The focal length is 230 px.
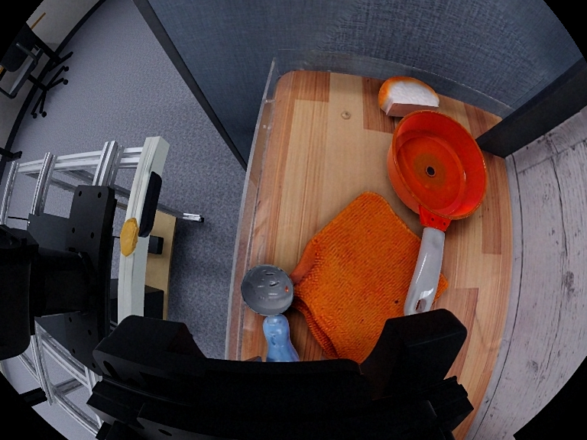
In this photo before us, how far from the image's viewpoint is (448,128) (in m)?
0.157

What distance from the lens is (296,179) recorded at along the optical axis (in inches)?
6.91

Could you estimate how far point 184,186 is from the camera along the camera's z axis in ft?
2.703

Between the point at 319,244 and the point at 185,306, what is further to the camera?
the point at 185,306

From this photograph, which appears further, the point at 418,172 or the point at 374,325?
the point at 418,172

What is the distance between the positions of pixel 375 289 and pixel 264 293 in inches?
3.15

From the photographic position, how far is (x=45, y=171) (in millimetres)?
206

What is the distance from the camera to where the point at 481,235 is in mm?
159

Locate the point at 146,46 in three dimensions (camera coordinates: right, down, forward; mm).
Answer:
(-1020, -1200, 1034)

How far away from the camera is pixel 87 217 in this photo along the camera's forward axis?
16.5 centimetres

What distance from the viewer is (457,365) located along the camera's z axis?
140mm

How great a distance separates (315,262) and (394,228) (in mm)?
64

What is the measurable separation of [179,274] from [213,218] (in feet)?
0.824

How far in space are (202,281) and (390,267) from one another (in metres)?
0.750

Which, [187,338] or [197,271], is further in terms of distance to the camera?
[197,271]

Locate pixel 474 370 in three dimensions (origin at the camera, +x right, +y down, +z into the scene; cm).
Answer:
(17.3, 14.4, 13.7)

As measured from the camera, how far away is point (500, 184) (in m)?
0.165
